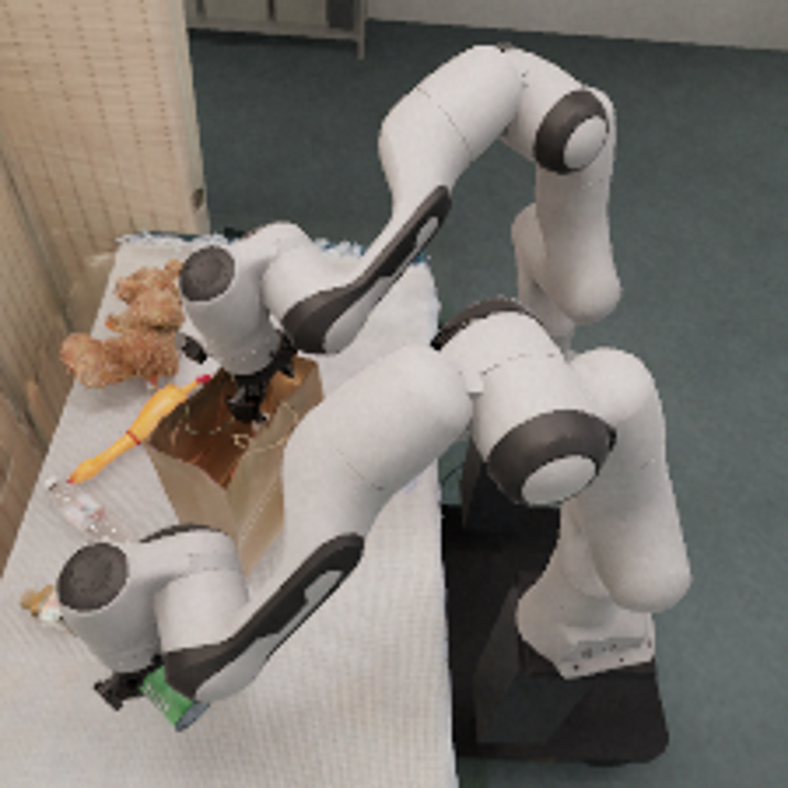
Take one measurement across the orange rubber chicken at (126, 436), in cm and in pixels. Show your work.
Physical size: about 25.8 cm
Edge pixels: (75, 482), (183, 385)
Size in pixels = sqrt((183 - 75)^2 + (482 - 385)^2) = 145 px
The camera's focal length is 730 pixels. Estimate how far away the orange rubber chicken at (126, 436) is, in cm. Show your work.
Distance = focal length * physical size / size in pixels = 730 * 25.8 / 145 = 129.9 cm
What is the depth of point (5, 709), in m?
1.060
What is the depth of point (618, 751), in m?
1.641
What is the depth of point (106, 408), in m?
1.411
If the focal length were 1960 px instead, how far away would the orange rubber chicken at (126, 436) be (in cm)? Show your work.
Distance = focal length * physical size / size in pixels = 1960 * 25.8 / 145 = 348.7 cm
